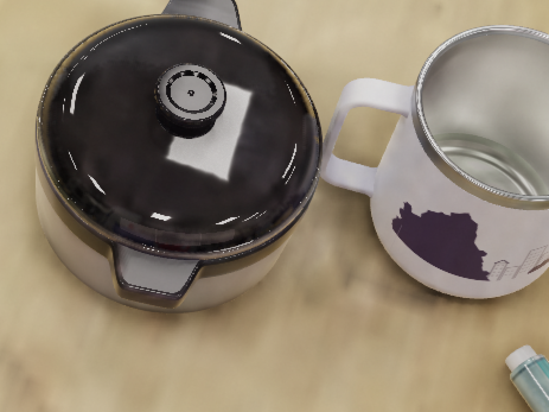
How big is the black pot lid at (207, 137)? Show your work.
Physical size ~ 12.3 cm
Endpoints: (36, 137), (322, 137)
Apparent size = 322 - 36 = 286 px
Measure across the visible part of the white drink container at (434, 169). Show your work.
Physical size ~ 11.0 cm
Endpoints: (434, 50), (434, 289)
Apparent size = 289 - 50 = 239 px
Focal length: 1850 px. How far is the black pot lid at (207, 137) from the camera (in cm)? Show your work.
Distance = focal length * physical size / apparent size = 1850 * 12.3 / 286 = 79.6 cm
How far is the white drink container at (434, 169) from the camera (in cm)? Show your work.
Distance = focal length * physical size / apparent size = 1850 * 11.0 / 239 = 85.1 cm
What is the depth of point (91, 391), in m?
0.795
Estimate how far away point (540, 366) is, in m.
0.802
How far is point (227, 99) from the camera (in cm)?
79.0
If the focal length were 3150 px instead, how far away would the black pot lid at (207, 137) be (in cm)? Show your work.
Distance = focal length * physical size / apparent size = 3150 * 12.3 / 286 = 135.5 cm
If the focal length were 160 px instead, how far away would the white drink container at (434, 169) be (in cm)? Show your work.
Distance = focal length * physical size / apparent size = 160 * 11.0 / 239 = 7.4 cm
